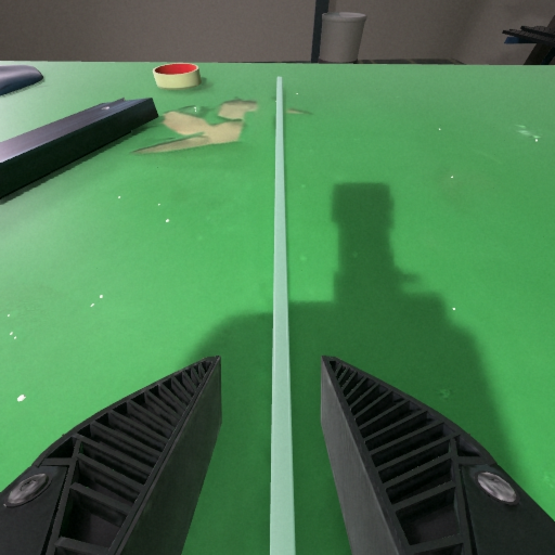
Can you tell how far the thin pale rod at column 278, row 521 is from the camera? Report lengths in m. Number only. 0.089
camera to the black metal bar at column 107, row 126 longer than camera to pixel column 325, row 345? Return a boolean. True
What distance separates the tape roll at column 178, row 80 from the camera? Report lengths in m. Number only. 0.408
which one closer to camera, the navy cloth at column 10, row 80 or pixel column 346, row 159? pixel column 346, row 159
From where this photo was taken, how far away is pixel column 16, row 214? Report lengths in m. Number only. 0.212
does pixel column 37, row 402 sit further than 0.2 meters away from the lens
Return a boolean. False
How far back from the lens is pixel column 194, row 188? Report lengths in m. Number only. 0.237
